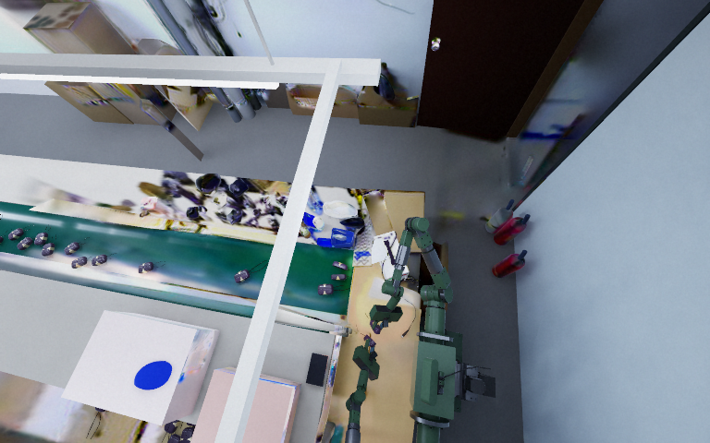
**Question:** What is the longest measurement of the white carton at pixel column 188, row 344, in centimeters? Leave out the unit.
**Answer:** 48.9

